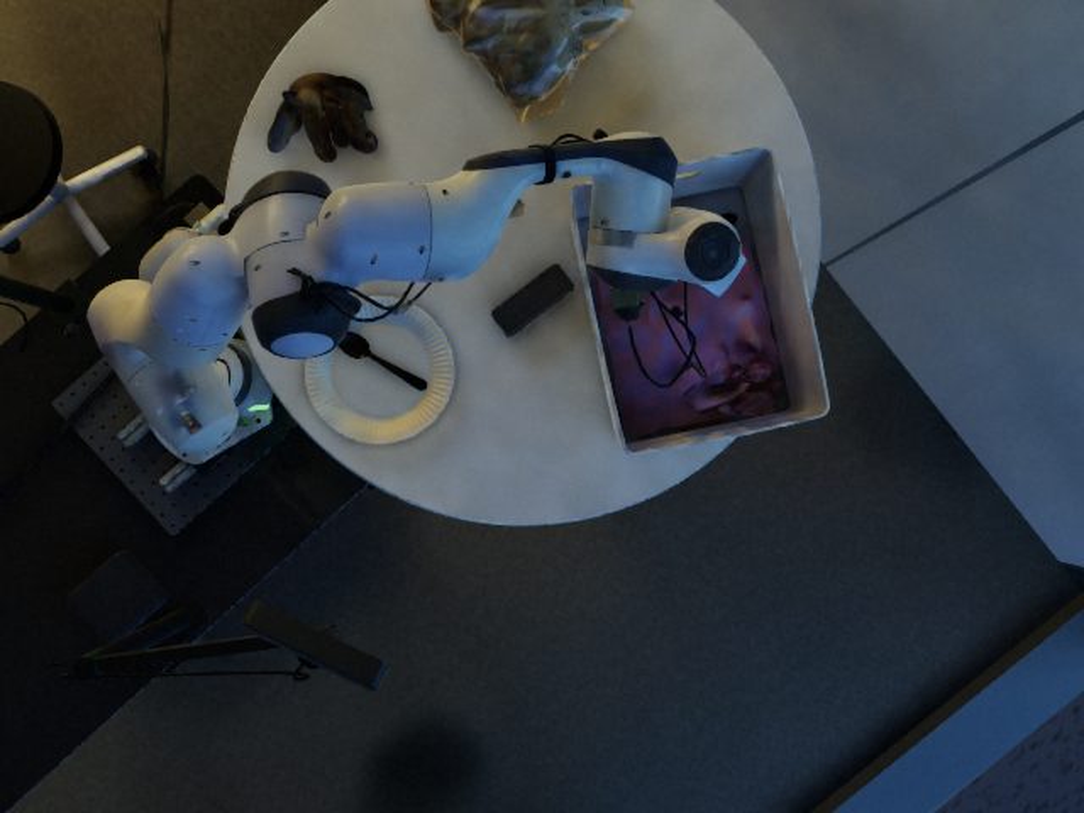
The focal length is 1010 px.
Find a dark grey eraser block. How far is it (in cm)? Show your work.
Position in the image: (553, 292)
Opposite edges: (498, 326), (567, 274)
Apparent span = sqrt((567 - 498)^2 + (326 - 274)^2) = 86 px
True span: about 12.9 cm
Distance = focal length * true span / apparent span = 1010 * 12.9 / 86 = 151.5 cm
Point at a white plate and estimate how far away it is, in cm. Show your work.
Position in the image: (402, 415)
Opposite edges: (308, 397), (453, 361)
Apparent span = sqrt((453 - 308)^2 + (397 - 361)^2) = 149 px
True span: about 22.5 cm
Distance = focal length * true span / apparent span = 1010 * 22.5 / 149 = 152.5 cm
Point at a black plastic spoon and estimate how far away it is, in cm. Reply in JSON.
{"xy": [354, 351], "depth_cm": 153.3}
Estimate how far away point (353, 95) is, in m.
1.528
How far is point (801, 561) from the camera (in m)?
2.634
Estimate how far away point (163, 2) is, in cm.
265.2
